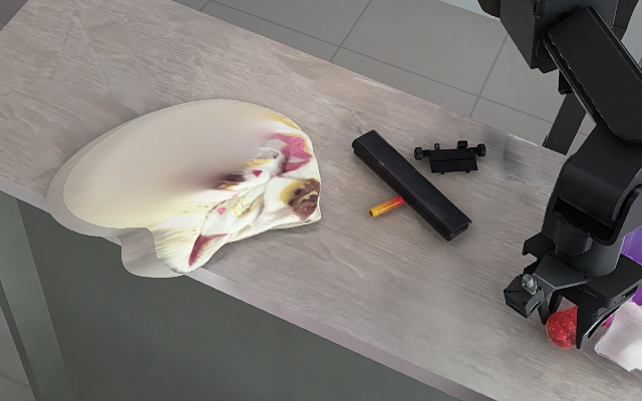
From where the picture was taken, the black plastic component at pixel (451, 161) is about 39.3 inches away.
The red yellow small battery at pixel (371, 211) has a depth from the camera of 36.7 inches.
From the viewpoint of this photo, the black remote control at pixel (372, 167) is 38.5 inches away.
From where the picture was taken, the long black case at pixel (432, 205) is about 36.8 inches away.
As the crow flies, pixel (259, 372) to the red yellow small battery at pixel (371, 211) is 16.6 inches.
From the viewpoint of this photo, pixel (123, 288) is 48.9 inches away.
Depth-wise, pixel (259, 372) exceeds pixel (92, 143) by 11.0 inches.
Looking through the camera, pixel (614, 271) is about 30.3 inches away.
